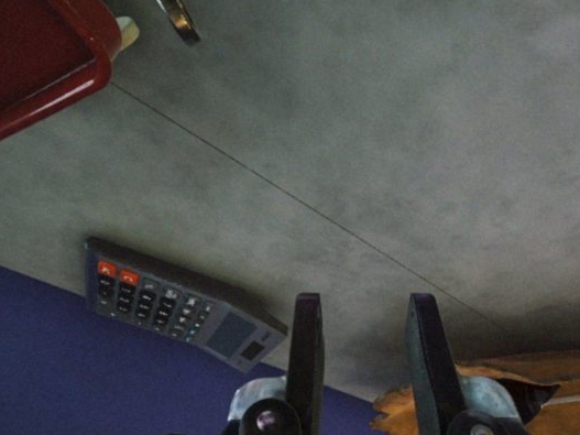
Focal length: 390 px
How far away does the gray calculator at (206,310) sit from the point where this was shot, in millimeters? Say it as you would aloud.
Two hundred seventy-five millimetres
Along the direction of approach, how far does point (13,214) lie ahead of the tips, in millimeters? Say it as you would aloud.
One hundred twenty-one millimetres
How far is point (33,337) from my fingertips, in millimeters? Say it as you would aloud.
Three hundred twenty-seven millimetres
